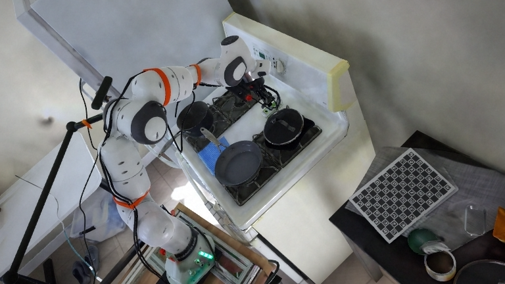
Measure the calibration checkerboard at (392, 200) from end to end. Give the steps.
Physical span ≈ 29.8 cm
Opposite edges: (368, 221), (433, 167)
Apparent span = √((433 - 368)² + (221 - 167)²) = 85 px
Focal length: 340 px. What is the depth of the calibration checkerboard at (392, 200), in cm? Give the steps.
Distance = focal length · physical span / apparent span = 340 · 29.8 / 85 = 119.2 cm
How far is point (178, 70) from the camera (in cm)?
102.0
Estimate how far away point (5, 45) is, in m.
2.17
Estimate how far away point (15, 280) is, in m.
1.18
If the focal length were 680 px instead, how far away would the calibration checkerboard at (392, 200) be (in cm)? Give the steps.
Distance = focal length · physical span / apparent span = 680 · 29.8 / 85 = 238.4 cm
